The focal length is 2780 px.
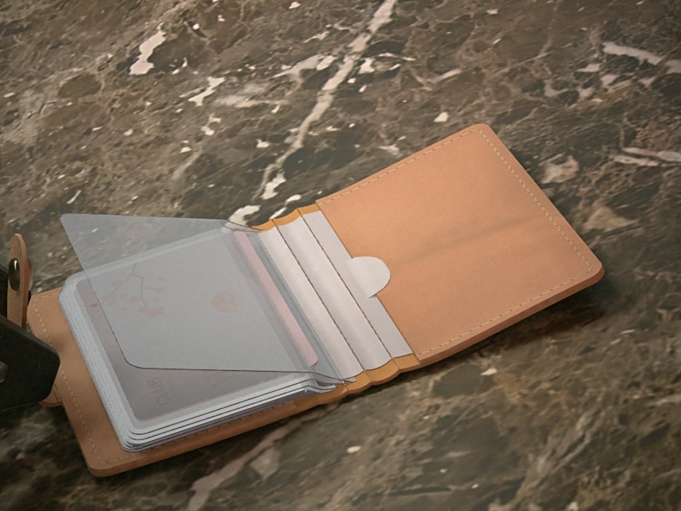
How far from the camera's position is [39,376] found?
0.784 m

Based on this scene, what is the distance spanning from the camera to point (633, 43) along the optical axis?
3.014 feet

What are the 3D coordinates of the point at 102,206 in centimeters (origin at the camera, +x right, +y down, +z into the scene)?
(-7.7, -1.6, 90.1)

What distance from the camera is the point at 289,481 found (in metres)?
0.749

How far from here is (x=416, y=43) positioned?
37.46 inches

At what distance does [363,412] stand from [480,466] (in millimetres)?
46

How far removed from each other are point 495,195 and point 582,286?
0.061m

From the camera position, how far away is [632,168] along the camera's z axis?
0.851 m

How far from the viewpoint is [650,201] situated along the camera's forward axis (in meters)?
0.832

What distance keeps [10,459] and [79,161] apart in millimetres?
169

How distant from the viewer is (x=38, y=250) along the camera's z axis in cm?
88.5

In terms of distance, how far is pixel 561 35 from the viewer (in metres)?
0.934

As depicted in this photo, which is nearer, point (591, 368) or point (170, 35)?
point (591, 368)

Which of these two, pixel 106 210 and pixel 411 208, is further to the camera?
pixel 106 210

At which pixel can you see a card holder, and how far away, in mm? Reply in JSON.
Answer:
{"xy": [142, 339], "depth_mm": 771}

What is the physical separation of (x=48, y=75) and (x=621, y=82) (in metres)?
0.215

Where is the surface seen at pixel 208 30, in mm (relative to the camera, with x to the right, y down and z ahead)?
(-47, -81, 995)

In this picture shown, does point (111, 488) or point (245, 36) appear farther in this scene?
point (245, 36)
